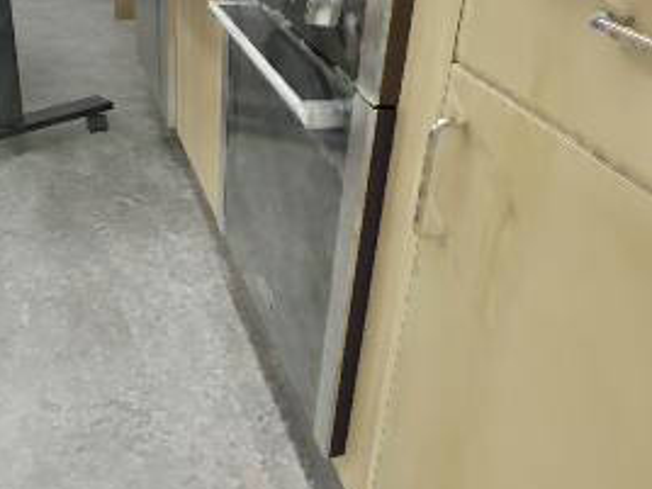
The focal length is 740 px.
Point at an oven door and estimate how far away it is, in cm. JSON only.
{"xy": [278, 227], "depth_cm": 101.4}
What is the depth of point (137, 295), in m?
1.411
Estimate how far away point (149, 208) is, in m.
1.707
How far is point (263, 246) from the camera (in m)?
1.093
